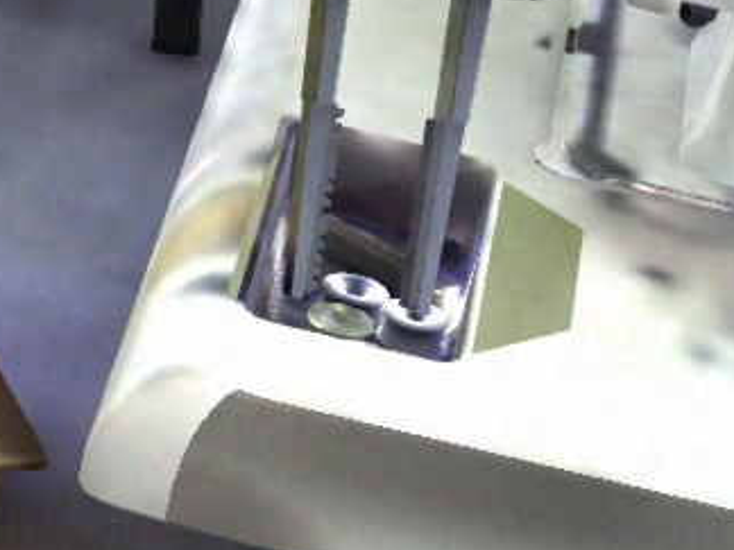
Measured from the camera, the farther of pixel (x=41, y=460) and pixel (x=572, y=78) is pixel (x=41, y=460).
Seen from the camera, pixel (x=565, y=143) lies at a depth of 1.4m.
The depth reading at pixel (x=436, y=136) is 1.3m.
